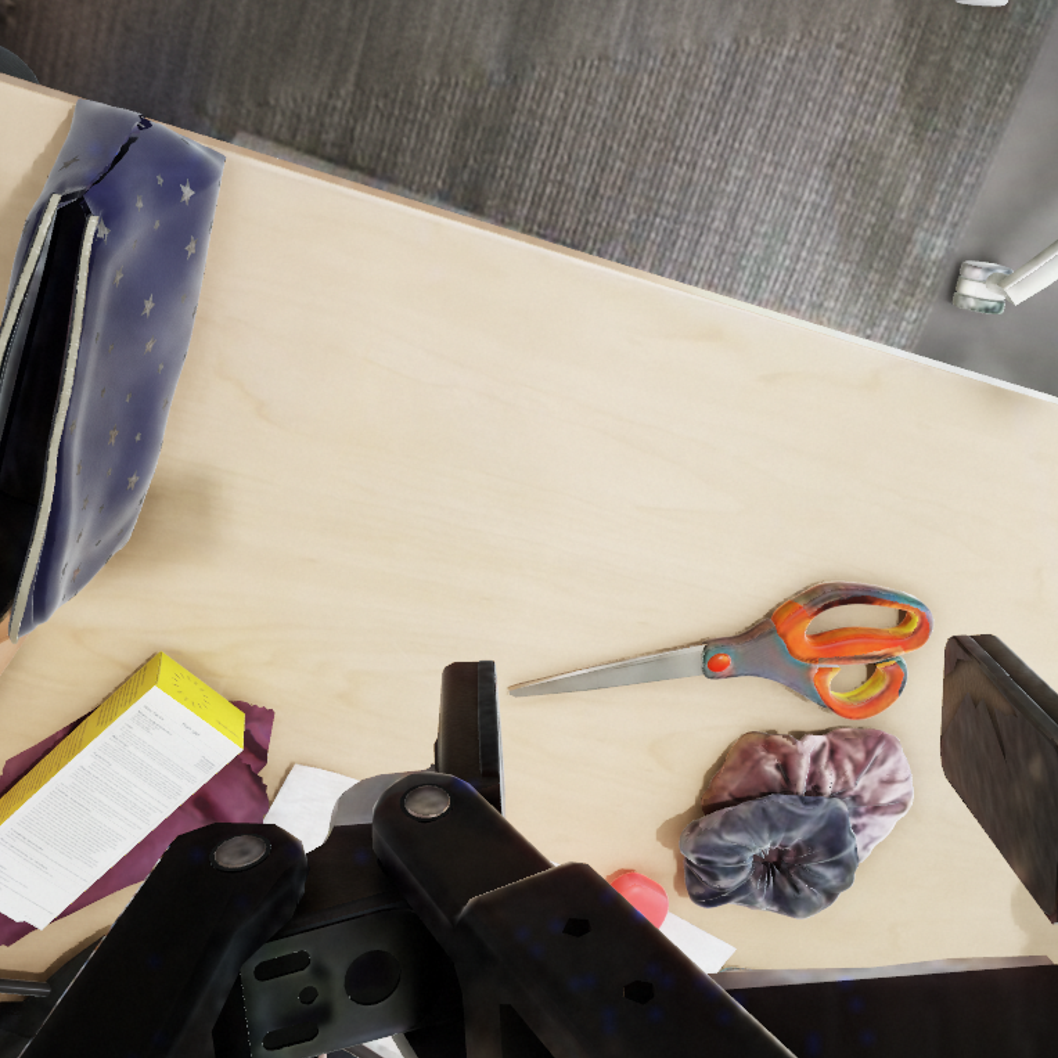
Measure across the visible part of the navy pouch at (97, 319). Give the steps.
Real size ≈ 18.5 cm
Opposite edges: (21, 636), (145, 119)
Size in pixels = √((145 - 21)² + (636 - 119)²) = 532 px
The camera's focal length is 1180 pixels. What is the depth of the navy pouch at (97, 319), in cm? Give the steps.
Distance from the camera = focal length · real size / size in pixels = 1180 · 18.5 / 532 = 41.0 cm
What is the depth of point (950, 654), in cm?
16.3
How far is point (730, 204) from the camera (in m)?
1.282
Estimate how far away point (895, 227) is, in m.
1.322
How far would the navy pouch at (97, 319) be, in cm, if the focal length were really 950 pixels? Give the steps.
Distance from the camera = focal length · real size / size in pixels = 950 · 18.5 / 532 = 33.0 cm
